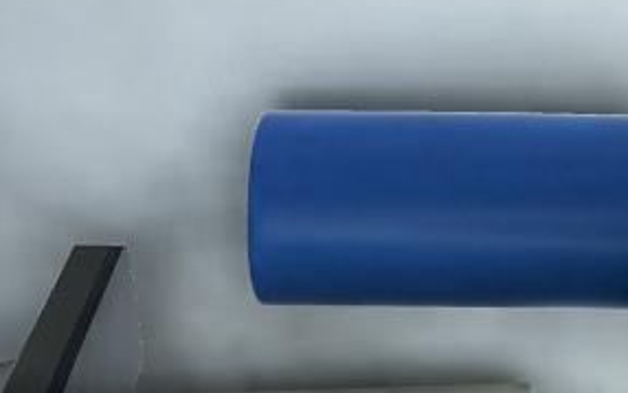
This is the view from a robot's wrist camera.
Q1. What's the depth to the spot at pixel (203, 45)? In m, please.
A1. 0.181 metres.

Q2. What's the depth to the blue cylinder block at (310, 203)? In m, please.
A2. 0.161 metres.

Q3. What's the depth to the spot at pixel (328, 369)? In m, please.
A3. 0.211 metres.

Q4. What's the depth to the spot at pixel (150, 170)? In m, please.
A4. 0.193 metres.

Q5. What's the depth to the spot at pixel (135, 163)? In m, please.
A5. 0.193 metres.

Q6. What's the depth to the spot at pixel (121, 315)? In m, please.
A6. 0.160 metres.

